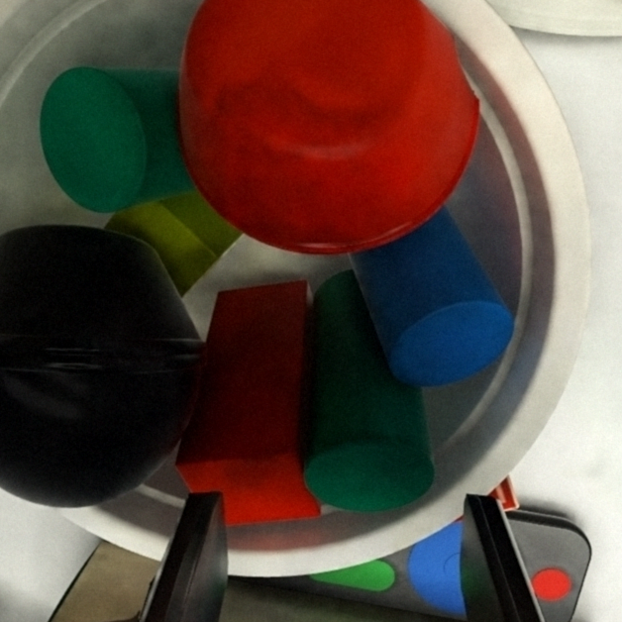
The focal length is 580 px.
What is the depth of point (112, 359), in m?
0.107
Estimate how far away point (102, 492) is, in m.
0.118
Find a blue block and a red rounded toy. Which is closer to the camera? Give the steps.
Blue block: at (448, 337), depth ~ 12.6 cm
Red rounded toy: at (349, 60), depth ~ 9.4 cm
Comparison: 9.4 < 12.6
Closer to the camera: red rounded toy
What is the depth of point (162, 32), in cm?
14.4
